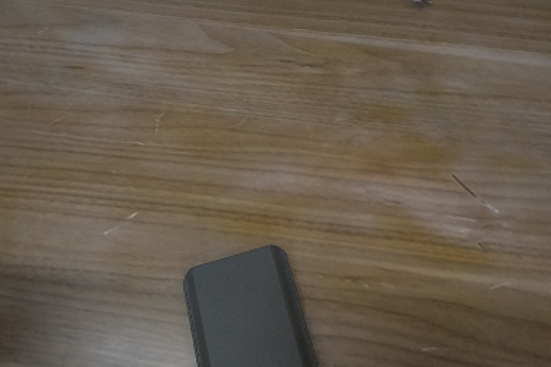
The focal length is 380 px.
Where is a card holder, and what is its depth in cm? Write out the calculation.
Position in the image: (264, 320)
Opposite edges: (193, 341), (305, 321)
Span in pixels = √((305 − 193)² + (341 − 321)²) = 114 px
Actual span ≈ 6.4 cm
Distance from the camera = focal length × actual span ÷ span in pixels = 380 × 6.4 ÷ 114 = 21.3 cm
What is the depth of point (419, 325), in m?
0.23
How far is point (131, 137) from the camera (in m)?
0.27
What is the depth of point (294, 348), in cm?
21.3
